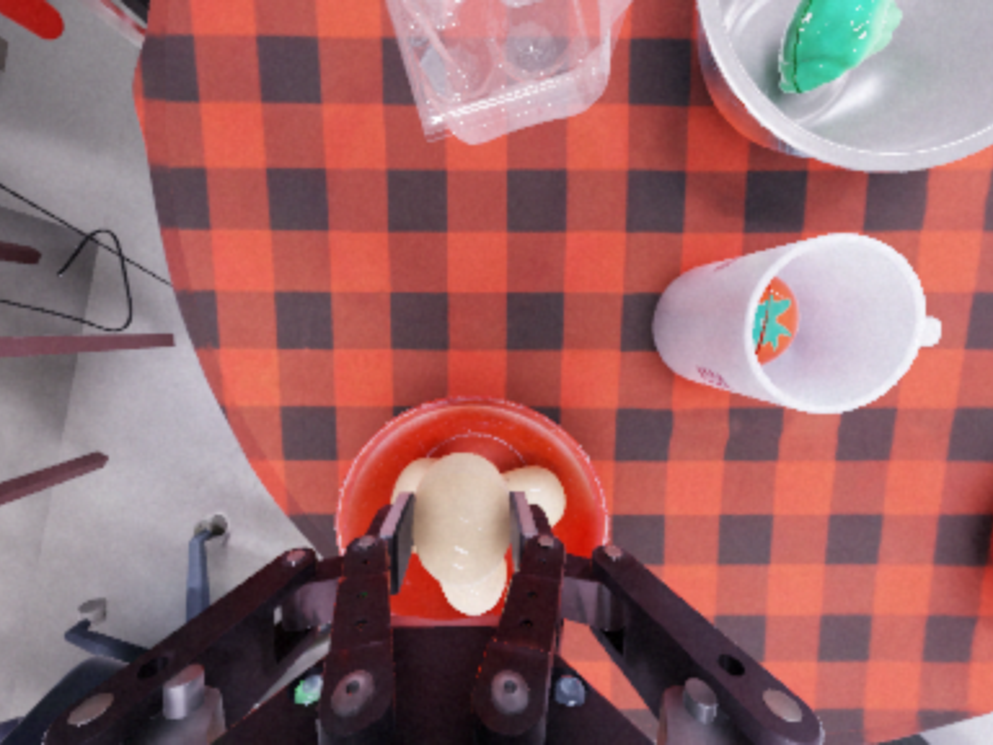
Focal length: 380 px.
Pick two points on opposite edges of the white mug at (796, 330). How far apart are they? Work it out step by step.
Physical size ≈ 7.9 cm
Edges: (776, 248), (817, 413)
Size in pixels = √((817 − 776)² + (413 − 248)²) = 170 px
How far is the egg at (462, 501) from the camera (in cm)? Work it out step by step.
Physical size ≈ 5.3 cm
Edges: (462, 453), (462, 587)
Size in pixels = 587 − 453 = 134 px
Distance = focal length × physical size ÷ size in pixels = 380 × 5.3 ÷ 134 = 15.0 cm
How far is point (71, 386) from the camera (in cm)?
102.5
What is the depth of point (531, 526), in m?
0.133
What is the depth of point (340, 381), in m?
0.275
